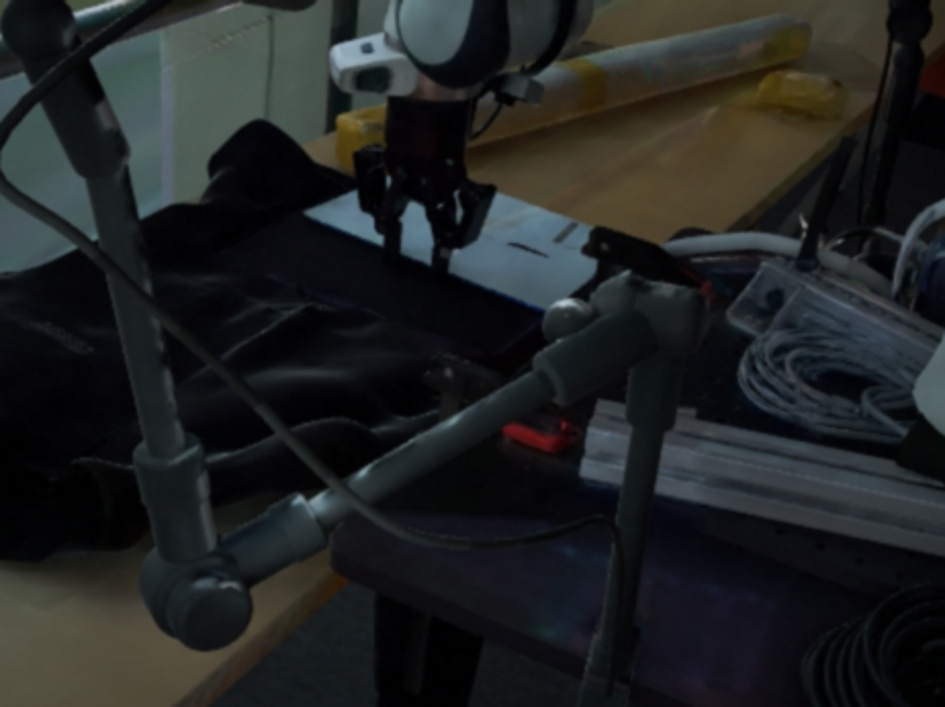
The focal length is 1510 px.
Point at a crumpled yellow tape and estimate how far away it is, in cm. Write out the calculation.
Position in the image: (827, 92)
Opposite edges: (759, 86), (846, 105)
Size in the image = √((846 − 759)² + (105 − 86)²) = 89 px
Actual size ≈ 11.9 cm
Depth = focal length × actual size / size in the image = 1510 × 11.9 / 89 = 201.9 cm
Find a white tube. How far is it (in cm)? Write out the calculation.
Position in the image: (620, 86)
Opposite edges: (627, 45), (642, 98)
Size in the image = √((642 − 627)² + (98 − 45)²) = 55 px
Actual size ≈ 7.2 cm
Depth = focal length × actual size / size in the image = 1510 × 7.2 / 55 = 197.7 cm
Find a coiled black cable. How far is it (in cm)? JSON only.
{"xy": [935, 622], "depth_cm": 82.6}
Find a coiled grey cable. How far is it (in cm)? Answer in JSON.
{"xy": [813, 348], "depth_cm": 110.9}
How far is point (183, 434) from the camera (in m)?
0.58
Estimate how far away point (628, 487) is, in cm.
73.8
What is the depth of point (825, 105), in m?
1.97
